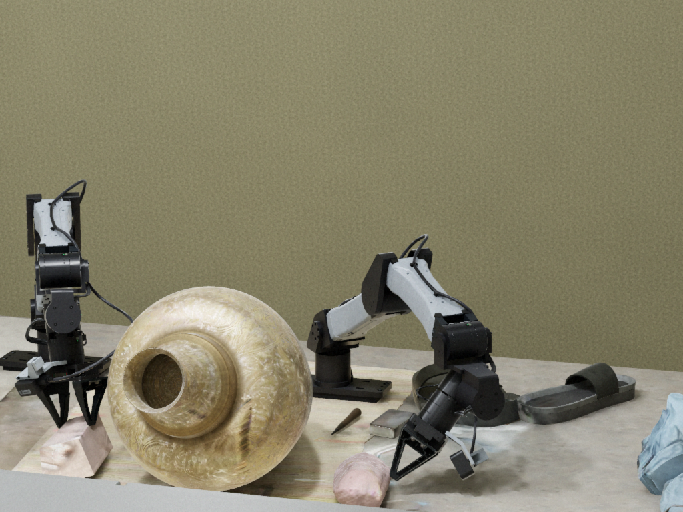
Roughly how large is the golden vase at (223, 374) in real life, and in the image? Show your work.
Real size ≈ 31.7 cm
Edge pixels: (136, 461), (281, 317)
Size in the image = sqrt((281 - 136)^2 + (461 - 317)^2) = 204 px
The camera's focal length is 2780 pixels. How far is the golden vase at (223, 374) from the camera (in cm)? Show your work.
Depth = focal length * real size / size in the image = 2780 * 31.7 / 204 = 432.0 cm
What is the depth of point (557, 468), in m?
4.503
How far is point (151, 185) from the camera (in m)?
5.232
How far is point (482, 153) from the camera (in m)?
5.014
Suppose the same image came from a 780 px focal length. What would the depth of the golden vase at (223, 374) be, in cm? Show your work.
Depth = focal length * real size / size in the image = 780 * 31.7 / 204 = 121.2 cm
